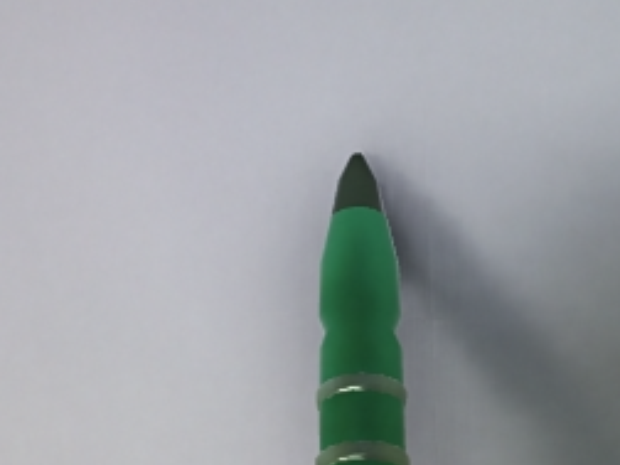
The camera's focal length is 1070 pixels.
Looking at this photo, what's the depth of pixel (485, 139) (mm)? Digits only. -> 119
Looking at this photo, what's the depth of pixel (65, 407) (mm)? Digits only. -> 150
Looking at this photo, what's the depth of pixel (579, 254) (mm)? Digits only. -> 119
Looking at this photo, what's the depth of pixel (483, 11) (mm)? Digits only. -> 115
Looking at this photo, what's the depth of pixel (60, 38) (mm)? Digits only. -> 134
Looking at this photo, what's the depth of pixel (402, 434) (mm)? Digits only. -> 104
